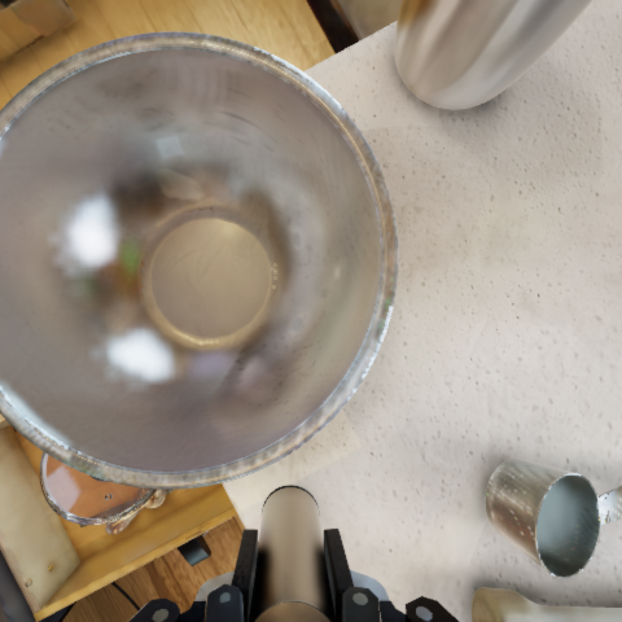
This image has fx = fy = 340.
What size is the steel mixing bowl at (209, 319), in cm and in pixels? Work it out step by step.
True size ≈ 19.8 cm
Opposite edges: (9, 422), (332, 98)
Apparent size = sqrt((332 - 9)^2 + (422 - 98)^2) = 457 px
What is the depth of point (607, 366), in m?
0.22
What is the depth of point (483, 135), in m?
0.22
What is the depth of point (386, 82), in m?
0.22
